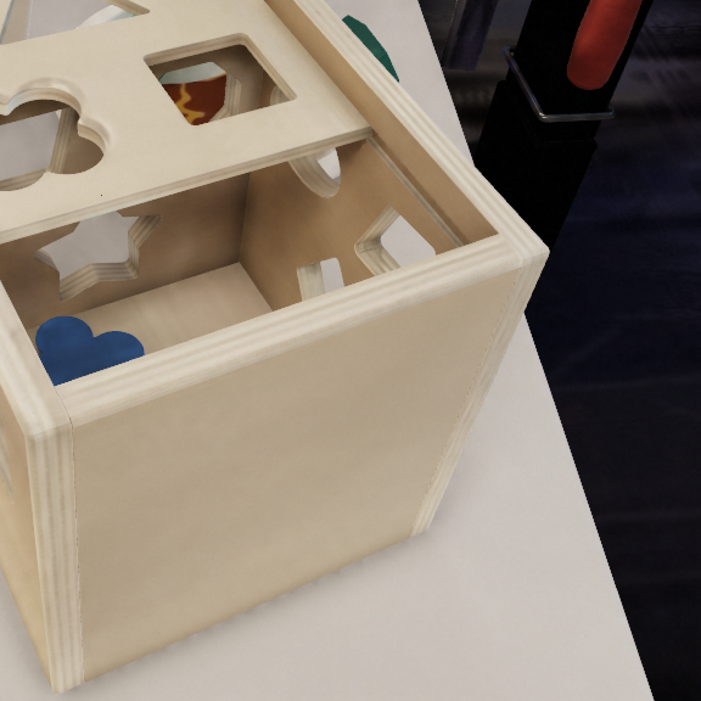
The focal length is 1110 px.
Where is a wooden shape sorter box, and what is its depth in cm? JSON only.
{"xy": [284, 431], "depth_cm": 28.2}
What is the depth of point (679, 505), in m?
1.309
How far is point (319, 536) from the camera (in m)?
0.345
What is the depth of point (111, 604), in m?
0.309
